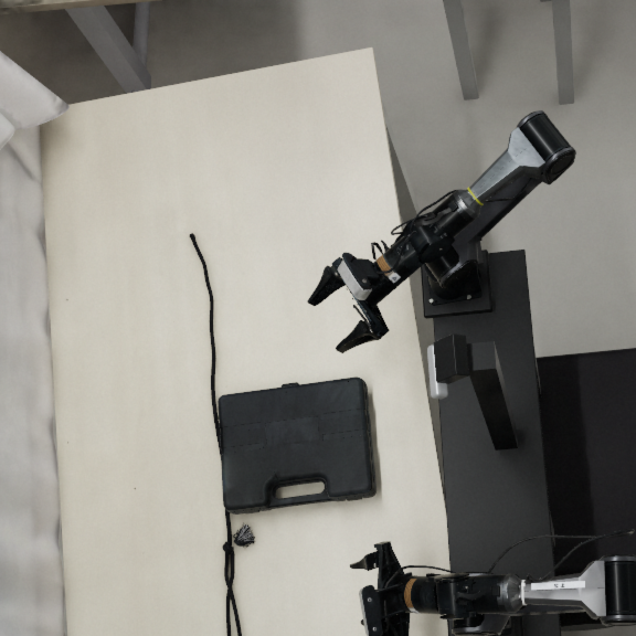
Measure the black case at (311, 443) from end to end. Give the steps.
Real span ≈ 27.1 cm
Opposite edges: (222, 452), (371, 438)
Apparent span = √((371 − 222)² + (452 − 438)²) = 150 px
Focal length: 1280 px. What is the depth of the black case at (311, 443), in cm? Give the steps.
Depth = focal length × real span ÷ apparent span = 1280 × 27.1 ÷ 150 = 231.3 cm
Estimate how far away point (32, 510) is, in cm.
223.1
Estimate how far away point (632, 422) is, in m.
2.49
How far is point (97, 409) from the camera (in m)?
2.40
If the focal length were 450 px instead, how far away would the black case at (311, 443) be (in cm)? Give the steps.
Depth = focal length × real span ÷ apparent span = 450 × 27.1 ÷ 150 = 81.3 cm
